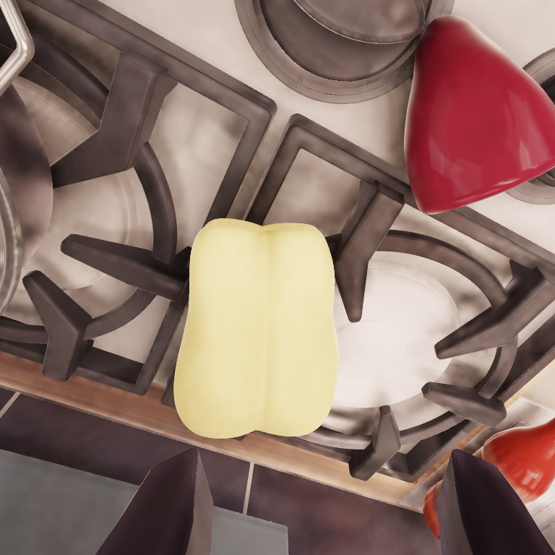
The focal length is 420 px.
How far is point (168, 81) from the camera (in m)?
0.12
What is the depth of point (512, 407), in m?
0.22
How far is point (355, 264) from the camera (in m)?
0.14
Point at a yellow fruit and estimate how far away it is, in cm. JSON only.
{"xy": [276, 289], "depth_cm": 10.1}
